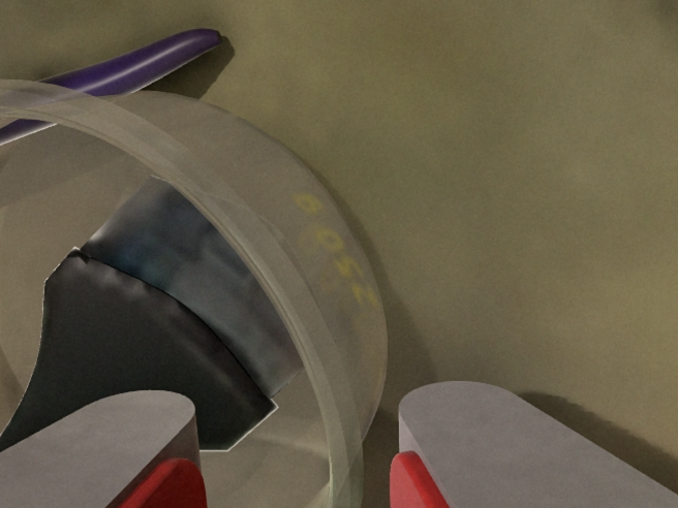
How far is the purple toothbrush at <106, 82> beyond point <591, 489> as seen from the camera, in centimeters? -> It's 7.5 cm deeper.
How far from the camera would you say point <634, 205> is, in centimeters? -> Close to 13.9 cm.
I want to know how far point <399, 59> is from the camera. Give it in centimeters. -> I'd say 15.2 cm.
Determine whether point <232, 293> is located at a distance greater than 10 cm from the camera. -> Yep.
